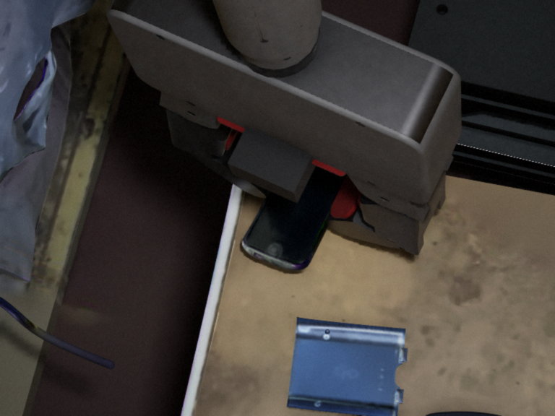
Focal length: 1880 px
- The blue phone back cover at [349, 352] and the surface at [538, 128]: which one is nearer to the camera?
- The blue phone back cover at [349, 352]
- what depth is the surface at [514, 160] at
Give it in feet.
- 5.5 feet
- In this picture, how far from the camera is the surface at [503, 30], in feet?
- 5.2 feet
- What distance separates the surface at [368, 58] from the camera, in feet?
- 3.0 feet
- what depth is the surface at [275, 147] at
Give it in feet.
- 3.3 feet
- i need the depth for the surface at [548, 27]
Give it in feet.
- 5.2 feet
